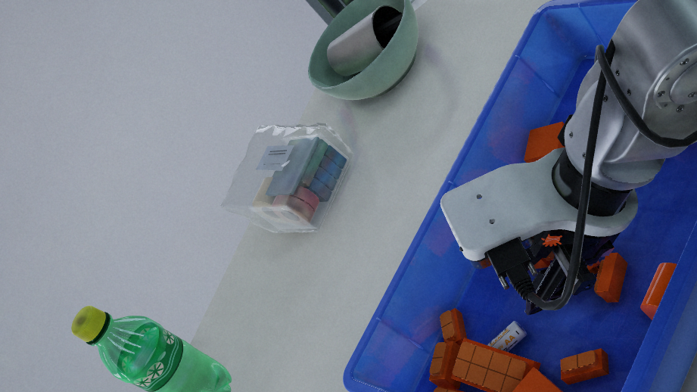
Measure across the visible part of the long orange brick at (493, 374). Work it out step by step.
Actual size: about 3.2 cm
Opposite edges: (488, 391), (502, 350)
Size in the image = sqrt((502 - 488)^2 + (391 - 350)^2) = 43 px
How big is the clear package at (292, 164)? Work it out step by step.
Actual size: about 12.4 cm
Opposite edges: (264, 229), (312, 122)
Size in the image = sqrt((312 - 264)^2 + (229 - 122)^2) = 117 px
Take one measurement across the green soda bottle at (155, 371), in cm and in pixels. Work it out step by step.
Actual size: about 5.7 cm
Opposite edges: (146, 391), (174, 335)
Size in the image = sqrt((174 - 146)^2 + (391 - 335)^2) = 63 px
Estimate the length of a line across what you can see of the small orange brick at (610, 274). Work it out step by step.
Actual size: about 3.5 cm
Opposite edges: (605, 300), (616, 252)
Size in the image = sqrt((616 - 605)^2 + (300 - 252)^2) = 49 px
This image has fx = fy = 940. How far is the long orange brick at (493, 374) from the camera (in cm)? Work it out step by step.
Distance = focal length * actual size / size in the image = 940 * 3.2 / 43 = 70.0 cm
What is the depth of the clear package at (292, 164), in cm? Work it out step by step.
Distance = focal length * actual size / size in the image = 940 * 12.4 / 117 = 99.6 cm
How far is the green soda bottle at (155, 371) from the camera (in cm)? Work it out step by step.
Distance = focal length * actual size / size in the image = 940 * 5.7 / 63 = 85.0 cm
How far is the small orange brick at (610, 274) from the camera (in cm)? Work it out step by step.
Distance = focal length * actual size / size in the image = 940 * 3.5 / 49 = 67.1 cm
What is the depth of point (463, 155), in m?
0.760
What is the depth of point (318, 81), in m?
1.029
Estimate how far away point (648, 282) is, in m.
0.653
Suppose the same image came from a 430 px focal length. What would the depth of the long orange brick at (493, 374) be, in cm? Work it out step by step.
Distance = focal length * actual size / size in the image = 430 * 3.2 / 43 = 32.0 cm
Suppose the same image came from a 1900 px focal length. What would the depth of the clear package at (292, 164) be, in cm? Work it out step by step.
Distance = focal length * actual size / size in the image = 1900 * 12.4 / 117 = 201.4 cm
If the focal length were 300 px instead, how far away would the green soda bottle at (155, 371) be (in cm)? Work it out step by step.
Distance = focal length * actual size / size in the image = 300 * 5.7 / 63 = 27.1 cm
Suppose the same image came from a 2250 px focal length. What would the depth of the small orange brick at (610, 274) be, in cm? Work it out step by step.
Distance = focal length * actual size / size in the image = 2250 * 3.5 / 49 = 160.7 cm
